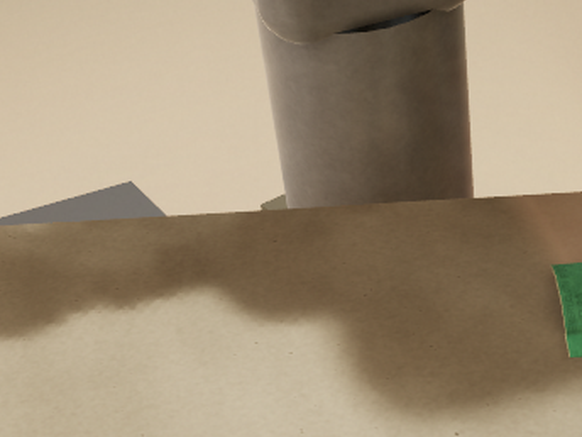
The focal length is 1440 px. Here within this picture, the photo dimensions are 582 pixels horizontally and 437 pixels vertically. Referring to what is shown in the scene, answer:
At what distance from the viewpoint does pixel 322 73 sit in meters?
1.131

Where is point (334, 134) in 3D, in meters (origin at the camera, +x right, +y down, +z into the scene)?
(0.035, -0.068, 1.167)

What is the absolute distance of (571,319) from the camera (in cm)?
100.0

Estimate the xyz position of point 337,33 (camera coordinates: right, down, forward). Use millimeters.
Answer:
(36, -141, 1103)

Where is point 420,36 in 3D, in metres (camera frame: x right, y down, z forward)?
(0.100, -0.141, 1.117)

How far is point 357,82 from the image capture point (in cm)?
112.8

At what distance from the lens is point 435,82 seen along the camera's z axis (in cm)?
115.2

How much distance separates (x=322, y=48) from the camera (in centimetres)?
111.5

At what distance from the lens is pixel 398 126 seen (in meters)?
1.158

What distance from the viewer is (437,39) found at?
113.1 centimetres

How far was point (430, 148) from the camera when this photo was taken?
1.186 metres

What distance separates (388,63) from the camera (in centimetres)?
111.9
